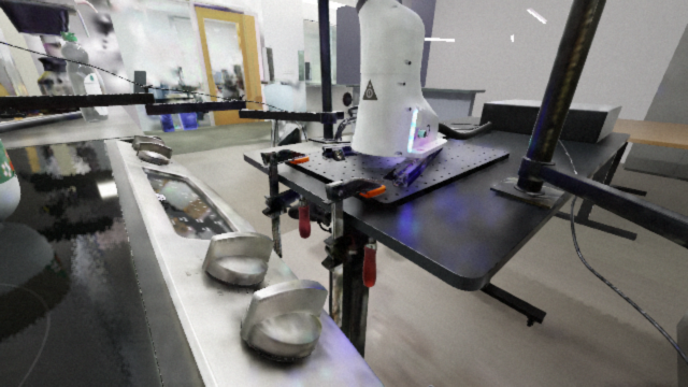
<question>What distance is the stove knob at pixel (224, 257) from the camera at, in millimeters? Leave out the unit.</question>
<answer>212</answer>
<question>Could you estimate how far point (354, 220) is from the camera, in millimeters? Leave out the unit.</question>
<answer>372</answer>
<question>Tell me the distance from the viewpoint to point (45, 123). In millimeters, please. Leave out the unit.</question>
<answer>735</answer>
